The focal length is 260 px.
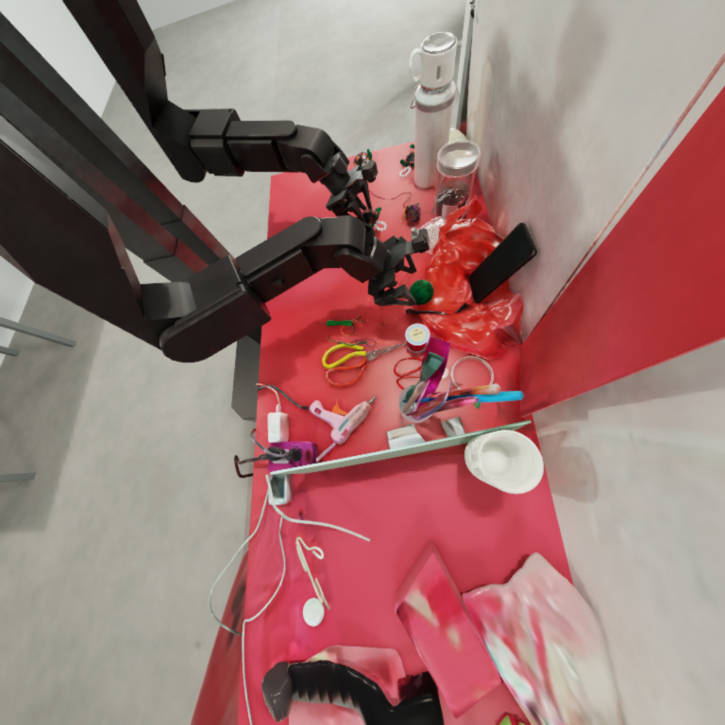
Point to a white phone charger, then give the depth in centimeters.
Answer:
[276,420], 55.0 centimeters

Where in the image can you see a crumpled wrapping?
(545, 678)

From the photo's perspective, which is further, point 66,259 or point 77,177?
point 77,177

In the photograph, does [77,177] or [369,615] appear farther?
[369,615]

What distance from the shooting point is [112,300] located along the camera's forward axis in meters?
0.33

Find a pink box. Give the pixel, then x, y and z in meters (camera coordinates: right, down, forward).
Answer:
(436,643), at (0.110, 0.416, 0.387)

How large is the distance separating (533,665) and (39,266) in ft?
2.62

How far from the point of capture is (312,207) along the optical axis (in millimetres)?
797

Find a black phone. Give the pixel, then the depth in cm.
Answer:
(510, 261), 50.7 cm

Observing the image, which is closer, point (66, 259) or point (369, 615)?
point (66, 259)

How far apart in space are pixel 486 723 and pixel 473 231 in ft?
2.85

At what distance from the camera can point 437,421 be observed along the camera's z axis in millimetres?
541

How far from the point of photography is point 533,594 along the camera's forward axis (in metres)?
0.40

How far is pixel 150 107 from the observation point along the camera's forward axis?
50.0cm

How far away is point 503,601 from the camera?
15.82 inches

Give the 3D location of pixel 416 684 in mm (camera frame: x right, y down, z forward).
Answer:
(84, 500, 405)

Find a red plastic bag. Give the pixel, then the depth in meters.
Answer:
[497,326], 0.541 meters

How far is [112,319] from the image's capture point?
0.35 meters

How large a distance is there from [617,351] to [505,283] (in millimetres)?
416

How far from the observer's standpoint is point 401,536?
1.604 ft

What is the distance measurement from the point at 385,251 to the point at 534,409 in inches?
14.37

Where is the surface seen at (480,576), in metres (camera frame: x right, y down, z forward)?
(0.204, 0.368, 0.450)
